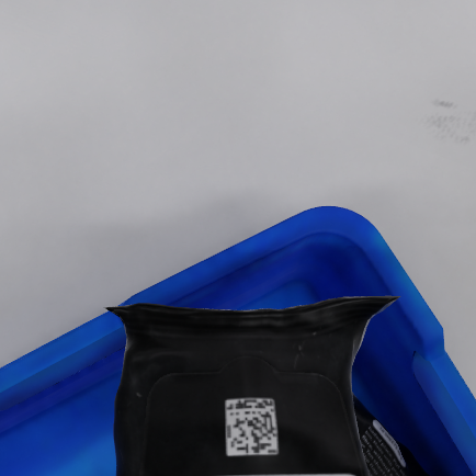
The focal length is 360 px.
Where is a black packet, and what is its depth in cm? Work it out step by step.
Position in the image: (211, 445)
Opposite edges: (112, 428), (357, 428)
Apparent span = 357 - 112 = 245 px
Actual span ~ 6.4 cm
Depth = focal length * actual span / apparent span = 360 * 6.4 / 245 = 9.4 cm
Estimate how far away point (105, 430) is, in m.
0.229
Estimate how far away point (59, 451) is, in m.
0.228
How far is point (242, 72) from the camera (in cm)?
26.6
